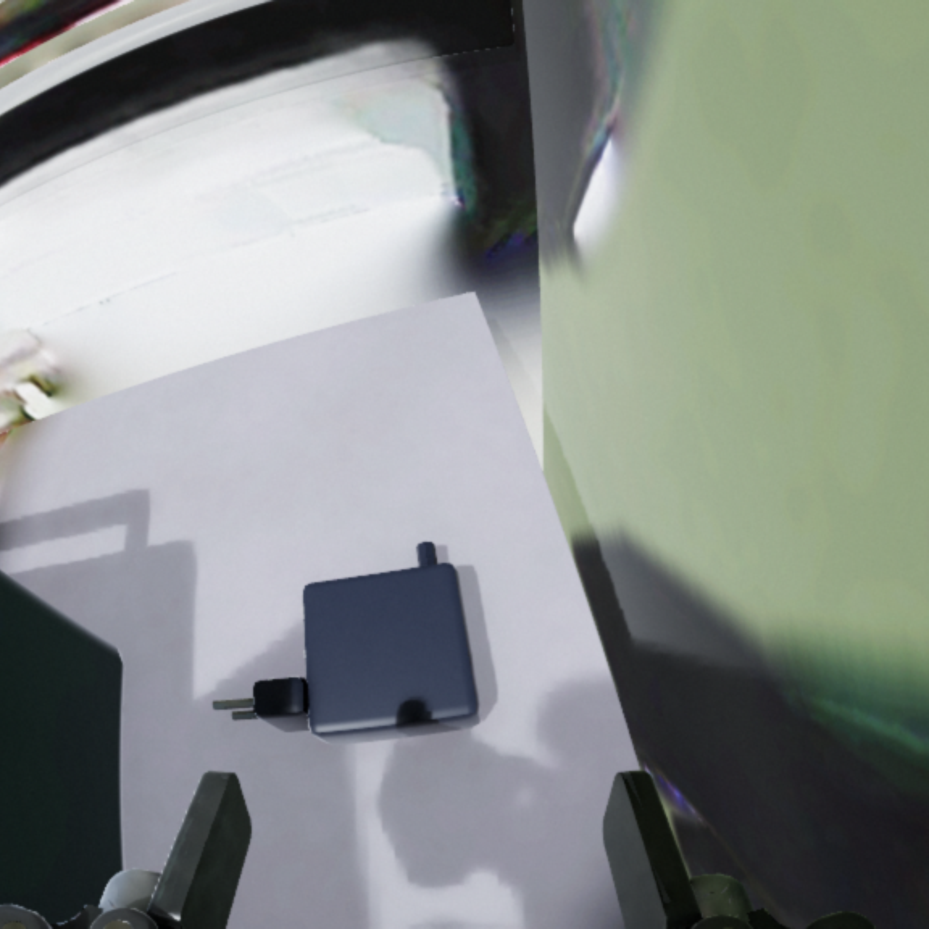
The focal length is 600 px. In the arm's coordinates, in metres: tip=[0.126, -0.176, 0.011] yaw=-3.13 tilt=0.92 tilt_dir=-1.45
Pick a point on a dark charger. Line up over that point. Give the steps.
Dark charger: at (395, 628)
Going straight down, the gripper lands at: (470, 800)
Offset right in the picture ≈ -0.024 m
Offset up in the picture ≈ 0.062 m
Picture right, in the arm's axes = (cos(yaw), sin(yaw)) = (cos(-3.13), sin(-3.13)) = (-1.000, -0.012)
Picture up, in the arm's axes = (-sin(yaw), cos(yaw)) = (0.012, -1.000)
Move = offset right × picture right + offset up × picture up = -0.024 × (-1.000, -0.012) + 0.062 × (0.012, -1.000) = (0.025, -0.062) m
Target = tip + move = (0.126, -0.176) + (0.025, -0.062) = (0.151, -0.238) m
Distance to move = √(0.025² + (-0.062)²) = 0.067 m
Lined up already (within 0.02 m)? 0.067 ≥ 0.02, so no
